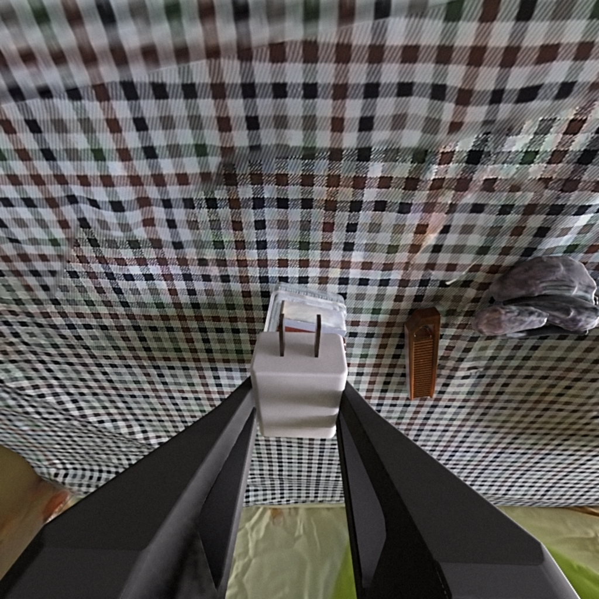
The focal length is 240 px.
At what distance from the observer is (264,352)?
3.58 inches

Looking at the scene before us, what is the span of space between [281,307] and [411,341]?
0.109 metres

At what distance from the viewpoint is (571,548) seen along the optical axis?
0.351m

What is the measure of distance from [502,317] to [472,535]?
162 mm

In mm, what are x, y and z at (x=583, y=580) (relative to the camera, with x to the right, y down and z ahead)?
(381, 377, 320)

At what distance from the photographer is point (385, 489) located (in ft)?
0.163

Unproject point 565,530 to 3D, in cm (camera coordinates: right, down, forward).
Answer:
(40.9, 35.5, 36.6)

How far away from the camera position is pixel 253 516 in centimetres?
40.6

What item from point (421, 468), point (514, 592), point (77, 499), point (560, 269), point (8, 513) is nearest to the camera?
point (514, 592)

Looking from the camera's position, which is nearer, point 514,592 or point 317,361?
point 514,592

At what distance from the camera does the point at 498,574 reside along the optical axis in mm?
33

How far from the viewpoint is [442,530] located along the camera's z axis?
0.125 feet

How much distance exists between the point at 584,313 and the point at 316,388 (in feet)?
0.603

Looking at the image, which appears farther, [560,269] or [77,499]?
[77,499]

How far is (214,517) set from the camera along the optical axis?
0.076 m

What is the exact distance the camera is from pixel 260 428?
0.108m

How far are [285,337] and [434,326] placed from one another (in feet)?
0.433
